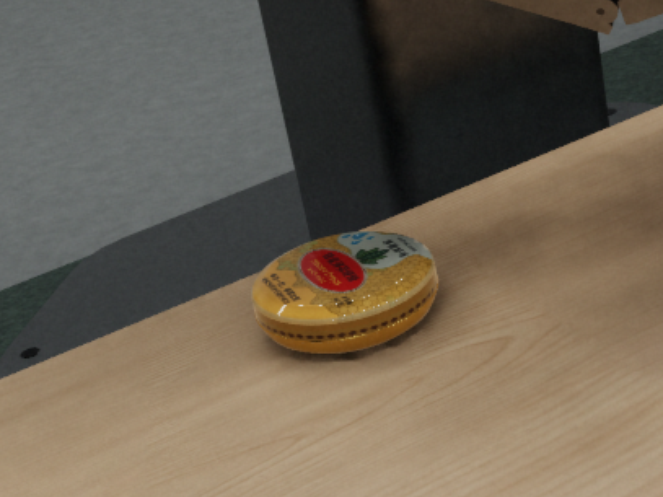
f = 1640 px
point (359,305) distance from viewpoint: 0.60 m.
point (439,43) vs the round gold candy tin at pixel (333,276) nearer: The round gold candy tin at pixel (333,276).
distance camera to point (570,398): 0.56 m.
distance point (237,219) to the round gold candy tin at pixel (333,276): 0.53 m.
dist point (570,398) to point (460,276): 0.11 m.
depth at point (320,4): 0.84 m.
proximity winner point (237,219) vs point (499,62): Point (499,62).
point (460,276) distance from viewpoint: 0.65 m.
